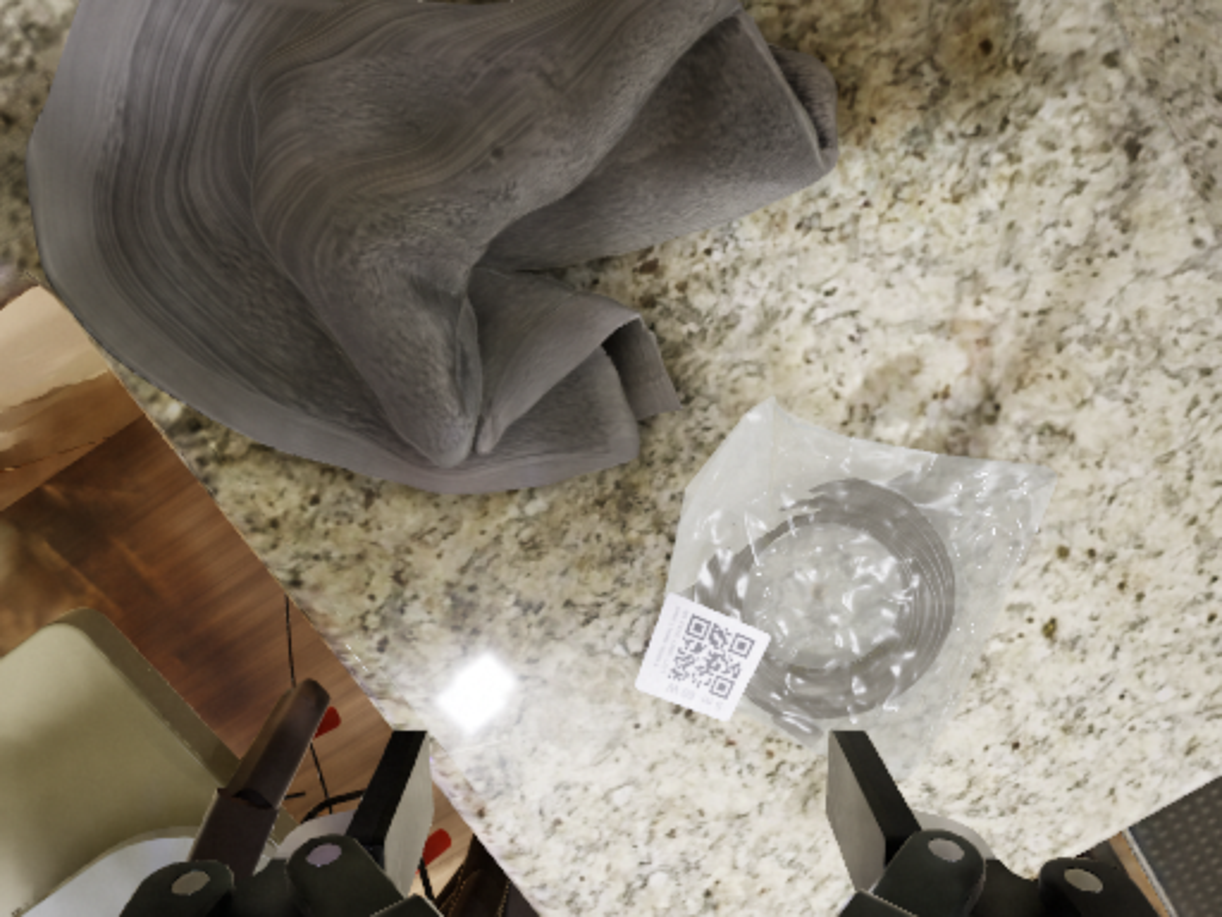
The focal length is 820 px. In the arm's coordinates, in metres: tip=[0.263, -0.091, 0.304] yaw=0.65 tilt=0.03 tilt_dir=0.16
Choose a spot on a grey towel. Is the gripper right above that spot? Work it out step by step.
Grey towel: at (292, 263)
Where the gripper would land: (605, 496)
Error right in the image ≈ -0.116 m
Error up in the image ≈ 0.110 m
Image right, in the arm's axes = (cos(yaw), sin(yaw)) = (cos(0.65), sin(0.65)) = (0.796, 0.605)
Image up, in the arm's axes = (-sin(yaw), cos(yaw)) = (-0.605, 0.796)
Move = error right × image right + error up × image up = -0.116 × (0.796, 0.605) + 0.110 × (-0.605, 0.796) = (-0.159, 0.017) m
Target = tip + move = (0.263, -0.091) + (-0.159, 0.017) = (0.104, -0.074) m
Length of the move = √((-0.159)² + 0.017²) = 0.160 m
Lined up (within 0.02 m)? 0.160 ≥ 0.02, so no
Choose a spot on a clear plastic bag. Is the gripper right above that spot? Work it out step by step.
Clear plastic bag: at (800, 643)
Where the gripper would land: (605, 496)
Error right in the image ≈ 0.096 m
Error up in the image ≈ -0.072 m
Image right, in the arm's axes = (cos(yaw), sin(yaw)) = (cos(0.65), sin(0.65)) = (0.796, 0.605)
Image up, in the arm's axes = (-sin(yaw), cos(yaw)) = (-0.605, 0.796)
Move = error right × image right + error up × image up = 0.096 × (0.796, 0.605) + (-0.072) × (-0.605, 0.796) = (0.120, 0.001) m
Target = tip + move = (0.263, -0.091) + (0.120, 0.001) = (0.383, -0.090) m
Length of the move = √(0.120² + 0.001²) = 0.120 m
Lined up (within 0.02 m)? 0.120 ≥ 0.02, so no
